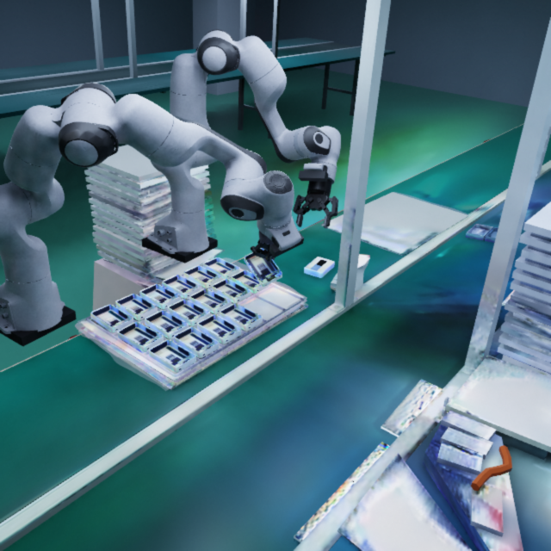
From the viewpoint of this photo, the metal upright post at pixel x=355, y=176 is one hundred sixty-one centimetres away.
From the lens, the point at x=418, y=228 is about two hundred thirty-seven centimetres away.
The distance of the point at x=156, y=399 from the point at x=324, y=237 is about one hundred six centimetres.
